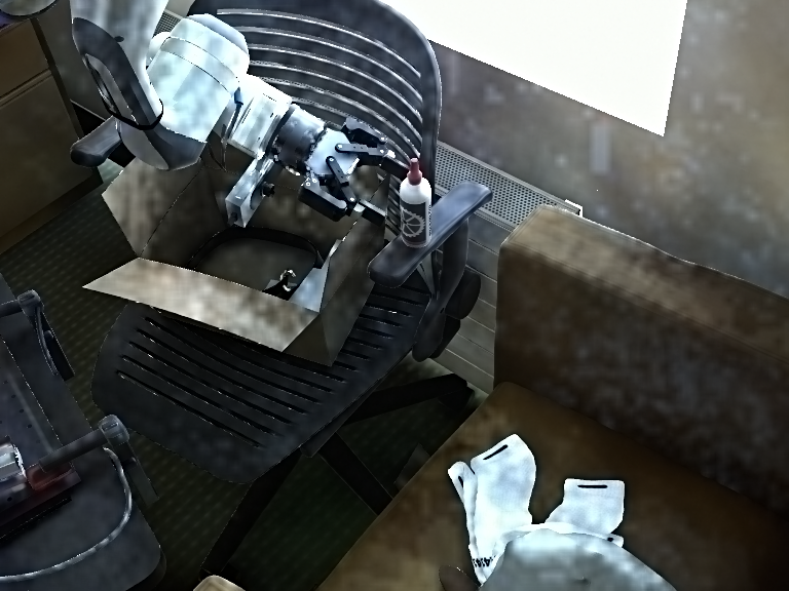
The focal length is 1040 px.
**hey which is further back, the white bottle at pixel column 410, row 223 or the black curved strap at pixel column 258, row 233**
The black curved strap is more distant.

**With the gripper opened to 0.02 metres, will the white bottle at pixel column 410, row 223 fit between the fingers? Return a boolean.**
false

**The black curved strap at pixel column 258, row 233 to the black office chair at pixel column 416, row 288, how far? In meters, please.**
About 0.29 metres apart.

